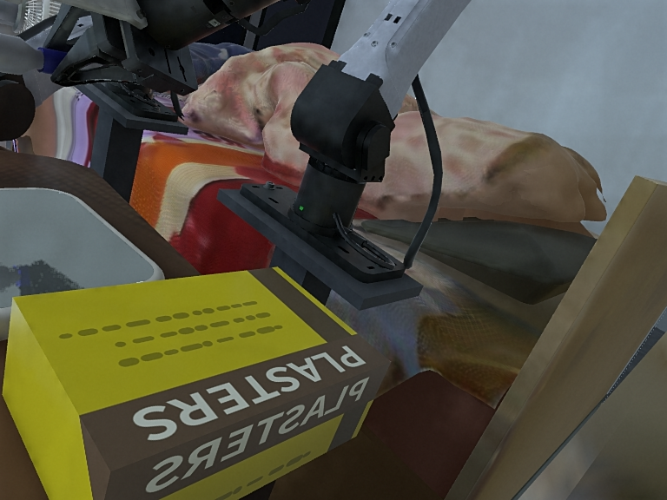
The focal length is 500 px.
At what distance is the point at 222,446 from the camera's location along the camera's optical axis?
191 millimetres

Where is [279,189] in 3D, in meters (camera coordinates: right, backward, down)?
(-0.063, -0.576, -0.070)

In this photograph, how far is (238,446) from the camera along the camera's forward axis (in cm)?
19.9

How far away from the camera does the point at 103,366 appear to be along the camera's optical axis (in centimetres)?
19.1

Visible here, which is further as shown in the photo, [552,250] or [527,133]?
[527,133]

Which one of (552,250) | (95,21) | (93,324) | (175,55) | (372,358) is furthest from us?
(552,250)

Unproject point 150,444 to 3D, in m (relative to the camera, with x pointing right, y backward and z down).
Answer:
(-0.062, -0.167, 0.065)

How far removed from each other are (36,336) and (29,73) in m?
0.470

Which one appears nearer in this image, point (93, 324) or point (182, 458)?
point (182, 458)

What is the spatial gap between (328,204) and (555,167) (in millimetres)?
629

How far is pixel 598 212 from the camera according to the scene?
3.494ft

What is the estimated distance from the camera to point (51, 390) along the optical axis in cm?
18.4

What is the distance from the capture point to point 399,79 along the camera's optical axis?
1.481ft

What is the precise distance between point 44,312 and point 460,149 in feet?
2.846

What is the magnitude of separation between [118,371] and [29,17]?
154.7 centimetres

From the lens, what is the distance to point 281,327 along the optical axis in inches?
10.15

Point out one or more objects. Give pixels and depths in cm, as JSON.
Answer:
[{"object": "yellow box", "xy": [222, 356], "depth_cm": 22.1}]

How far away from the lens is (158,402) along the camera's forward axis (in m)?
0.185
